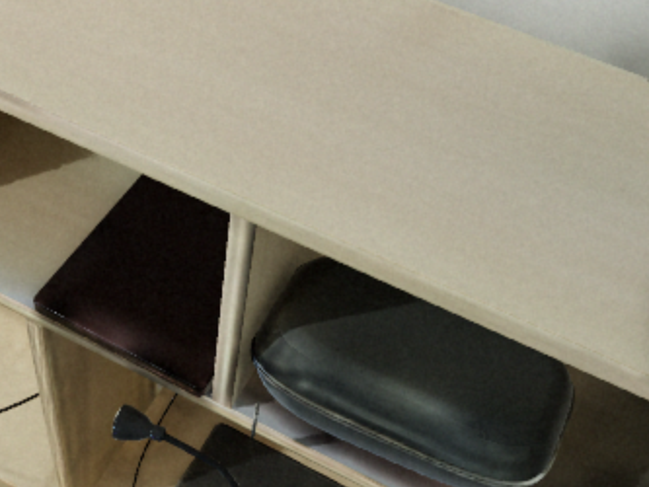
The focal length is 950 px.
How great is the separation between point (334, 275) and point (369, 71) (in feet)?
0.561

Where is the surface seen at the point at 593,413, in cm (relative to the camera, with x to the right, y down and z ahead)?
(23.8, 15.3, 86.5)

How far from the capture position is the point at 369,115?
26.11 inches

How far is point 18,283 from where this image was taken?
86.1cm

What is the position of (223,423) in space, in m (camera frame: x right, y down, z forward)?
(-0.143, 0.255, 1.322)

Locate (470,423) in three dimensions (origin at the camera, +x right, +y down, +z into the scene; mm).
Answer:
(108, 134, 712)

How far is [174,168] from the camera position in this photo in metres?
0.609

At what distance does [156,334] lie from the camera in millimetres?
830

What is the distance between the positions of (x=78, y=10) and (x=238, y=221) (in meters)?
0.208

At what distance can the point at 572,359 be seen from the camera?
1.883 ft

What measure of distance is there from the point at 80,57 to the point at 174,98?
0.250ft

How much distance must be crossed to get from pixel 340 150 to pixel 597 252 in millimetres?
174

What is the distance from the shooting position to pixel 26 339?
53.67 inches

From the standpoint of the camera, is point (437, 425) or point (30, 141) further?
point (30, 141)

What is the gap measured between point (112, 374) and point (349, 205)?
0.598 m

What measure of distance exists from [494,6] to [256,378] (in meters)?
0.364

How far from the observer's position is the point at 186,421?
1.318 meters

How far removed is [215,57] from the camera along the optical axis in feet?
2.232

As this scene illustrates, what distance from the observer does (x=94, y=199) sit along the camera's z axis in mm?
939
